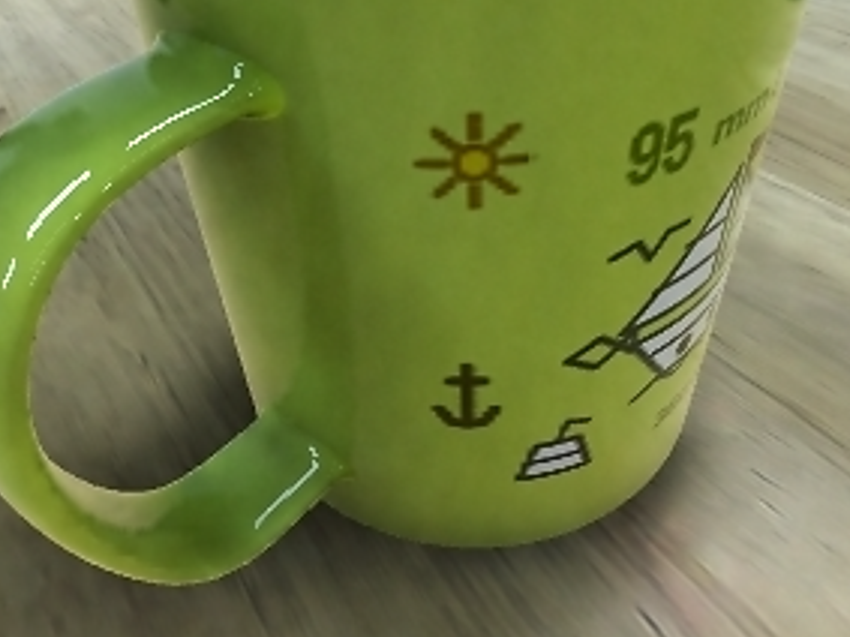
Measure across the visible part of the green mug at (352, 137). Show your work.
True size ≈ 7.4 cm
Endpoints: (111, 67), (735, 250)
Apparent size = √((735 − 111)² + (250 − 67)²) = 650 px
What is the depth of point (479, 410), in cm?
9.1
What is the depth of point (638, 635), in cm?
10.1
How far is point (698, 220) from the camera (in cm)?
8.1
